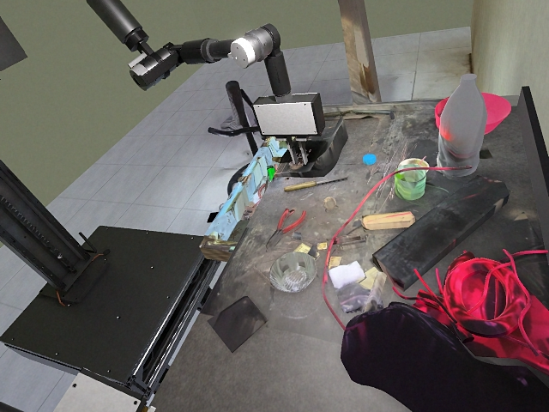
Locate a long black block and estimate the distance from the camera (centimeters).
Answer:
(435,236), 61.5 centimeters

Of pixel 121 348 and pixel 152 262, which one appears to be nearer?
pixel 121 348

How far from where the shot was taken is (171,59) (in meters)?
0.87

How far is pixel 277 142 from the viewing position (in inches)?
43.82

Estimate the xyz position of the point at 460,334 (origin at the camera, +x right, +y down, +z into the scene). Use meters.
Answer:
(0.267, 0.184, 0.494)

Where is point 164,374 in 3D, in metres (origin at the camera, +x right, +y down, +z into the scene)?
(-0.357, 0.547, 1.116)

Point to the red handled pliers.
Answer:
(275, 235)

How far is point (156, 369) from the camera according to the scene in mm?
1001

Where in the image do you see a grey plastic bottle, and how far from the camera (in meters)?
(463, 151), 0.686 meters

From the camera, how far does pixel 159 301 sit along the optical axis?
3.449 ft

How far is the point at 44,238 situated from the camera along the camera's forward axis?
105.6 centimetres

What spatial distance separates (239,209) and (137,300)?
461mm

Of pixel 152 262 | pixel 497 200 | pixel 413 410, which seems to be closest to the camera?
pixel 413 410

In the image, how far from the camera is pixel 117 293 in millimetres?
1119

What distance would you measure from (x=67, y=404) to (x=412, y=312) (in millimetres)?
456

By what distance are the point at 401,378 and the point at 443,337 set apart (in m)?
0.09

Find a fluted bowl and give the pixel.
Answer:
(301, 270)

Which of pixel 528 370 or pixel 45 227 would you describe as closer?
pixel 528 370

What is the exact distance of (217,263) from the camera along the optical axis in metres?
1.28

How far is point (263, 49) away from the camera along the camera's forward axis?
25.57 inches

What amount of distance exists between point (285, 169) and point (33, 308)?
0.98 m
